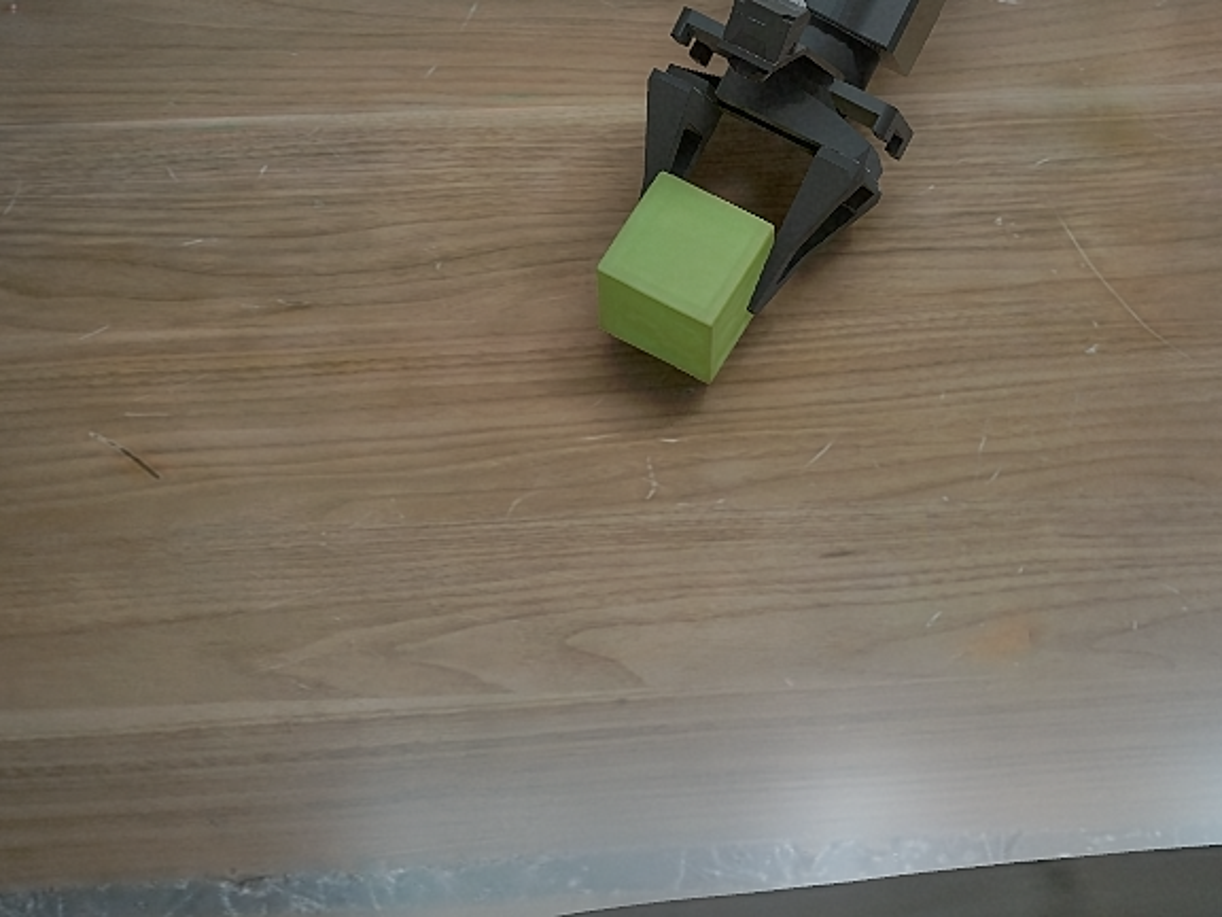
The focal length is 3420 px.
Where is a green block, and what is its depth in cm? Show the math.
Position in the image: (709, 279)
Opposite edges: (644, 350), (721, 199)
Span in pixels = sqrt((721 - 644)^2 + (350 - 199)^2) = 169 px
Real span: about 7.4 cm
Depth = focal length * real span / span in pixels = 3420 * 7.4 / 169 = 149.8 cm
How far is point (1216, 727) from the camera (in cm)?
139.7
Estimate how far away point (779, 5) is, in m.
1.36
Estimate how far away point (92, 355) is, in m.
1.48
